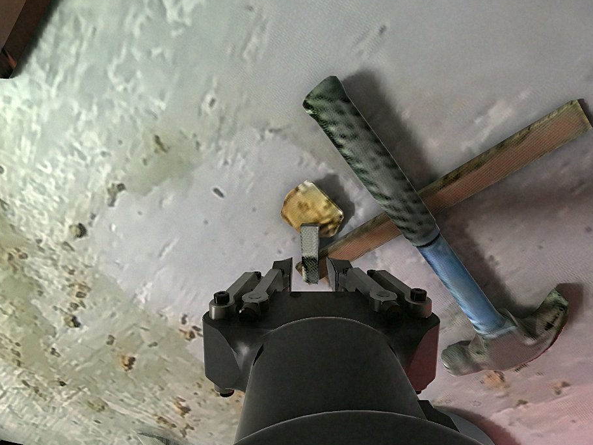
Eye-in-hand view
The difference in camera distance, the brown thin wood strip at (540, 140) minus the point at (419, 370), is 96 mm.
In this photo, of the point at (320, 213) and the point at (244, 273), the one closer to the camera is the point at (244, 273).
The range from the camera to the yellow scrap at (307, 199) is 250 mm.
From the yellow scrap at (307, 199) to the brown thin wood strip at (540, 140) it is 167 mm.
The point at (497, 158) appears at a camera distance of 215 mm.
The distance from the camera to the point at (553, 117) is 200 mm.
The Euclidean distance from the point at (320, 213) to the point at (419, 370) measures 160 mm.
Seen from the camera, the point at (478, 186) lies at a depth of 225 mm.
